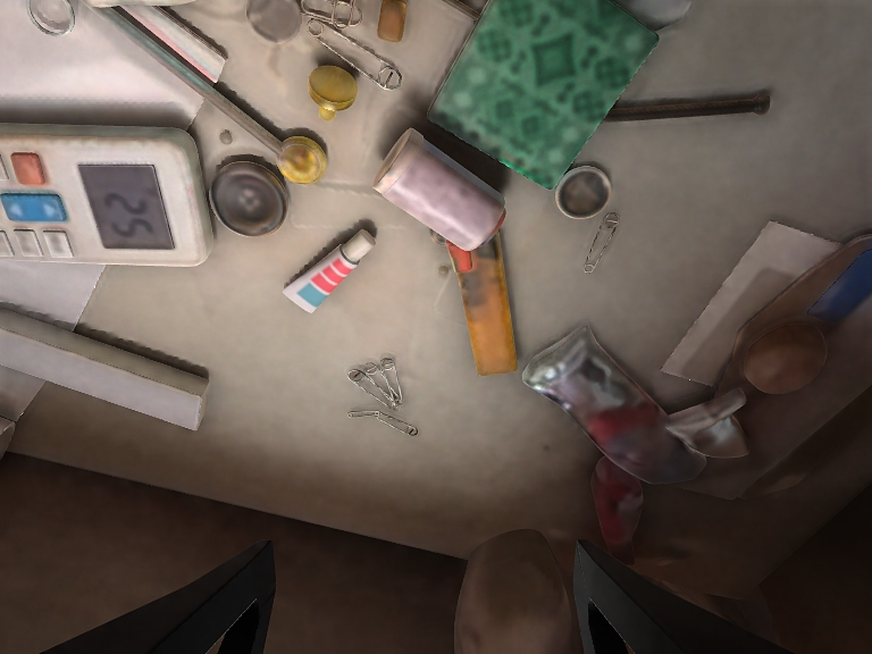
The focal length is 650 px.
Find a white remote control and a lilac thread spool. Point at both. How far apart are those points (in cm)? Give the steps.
White remote control: pixel (112, 207), depth ≈ 25.5 cm
Lilac thread spool: pixel (436, 174), depth ≈ 23.9 cm
Difference across the image ≈ 12.8 cm
Depth difference = 25.5 − 23.9 = 1.6 cm
Straight-line distance = √(difference across the image² + depth difference²) = √(12.8² + 1.6²) = 12.9 cm
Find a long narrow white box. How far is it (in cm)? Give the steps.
Pixel: (125, 386)
Edges: (90, 395), (107, 345)
Size in the image = √((107 − 90)² + (395 − 345)²) = 53 px
Real size ≈ 2.7 cm
Depth = focal length × real size / size in the image = 650 × 2.7 / 53 = 33.1 cm
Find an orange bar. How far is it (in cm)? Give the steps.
Pixel: (494, 354)
Edges: (464, 308), (508, 301)
Size in the image = √((508 − 464)² + (308 − 301)²) = 45 px
Real size ≈ 2.0 cm
Depth = focal length × real size / size in the image = 650 × 2.0 / 45 = 28.9 cm
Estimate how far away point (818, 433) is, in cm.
34.0
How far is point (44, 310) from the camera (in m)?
0.306
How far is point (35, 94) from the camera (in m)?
0.247
